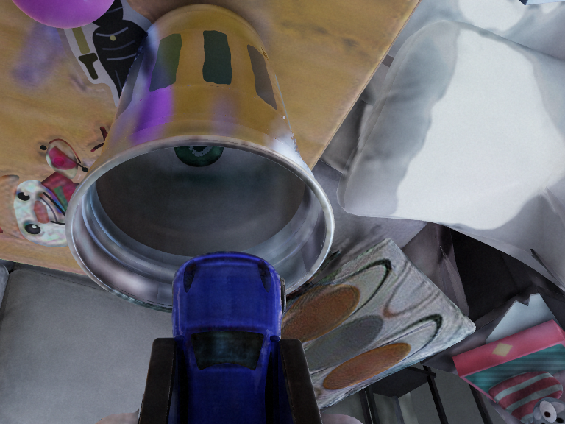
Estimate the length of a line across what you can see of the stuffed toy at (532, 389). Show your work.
Physical span ≈ 11.5 cm
Edge pixels: (532, 371), (532, 421)
Apparent span = 421 - 371 = 50 px
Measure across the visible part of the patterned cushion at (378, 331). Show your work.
Physical span ≈ 27.7 cm
Edge pixels: (343, 265), (399, 370)
Apparent span = √((399 - 343)² + (370 - 265)²) = 119 px
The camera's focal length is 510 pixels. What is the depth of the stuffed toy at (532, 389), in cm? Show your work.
Distance from the camera = focal length × physical span / apparent span = 510 × 11.5 / 50 = 117.3 cm
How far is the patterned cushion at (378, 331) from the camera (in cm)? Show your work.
Distance from the camera = focal length × physical span / apparent span = 510 × 27.7 / 119 = 118.7 cm
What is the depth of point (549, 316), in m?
1.196
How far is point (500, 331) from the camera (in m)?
1.244
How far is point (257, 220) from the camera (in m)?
0.236
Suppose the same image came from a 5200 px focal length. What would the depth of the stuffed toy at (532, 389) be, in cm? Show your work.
Distance from the camera = focal length × physical span / apparent span = 5200 × 11.5 / 50 = 1196.0 cm
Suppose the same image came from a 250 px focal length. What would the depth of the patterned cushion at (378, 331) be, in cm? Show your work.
Distance from the camera = focal length × physical span / apparent span = 250 × 27.7 / 119 = 58.2 cm
